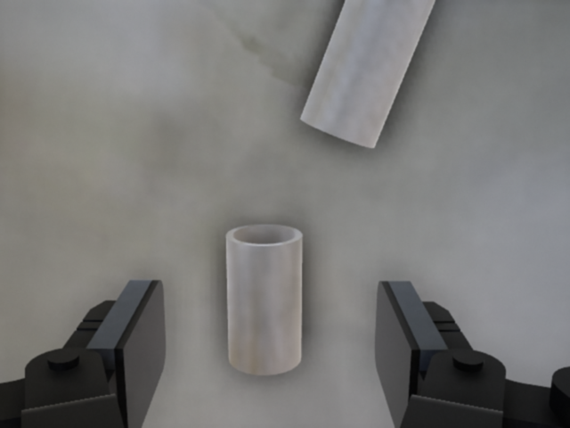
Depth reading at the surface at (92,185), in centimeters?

17.2 cm

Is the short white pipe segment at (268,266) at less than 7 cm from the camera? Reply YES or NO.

NO

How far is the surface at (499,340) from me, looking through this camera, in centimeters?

18.7 cm

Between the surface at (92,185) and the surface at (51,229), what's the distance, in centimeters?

1.6 cm

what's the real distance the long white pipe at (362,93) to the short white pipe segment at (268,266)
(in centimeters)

4.6 cm

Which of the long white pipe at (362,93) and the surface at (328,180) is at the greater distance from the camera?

the surface at (328,180)

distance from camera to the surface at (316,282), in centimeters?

18.1 cm

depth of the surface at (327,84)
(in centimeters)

15.1 cm

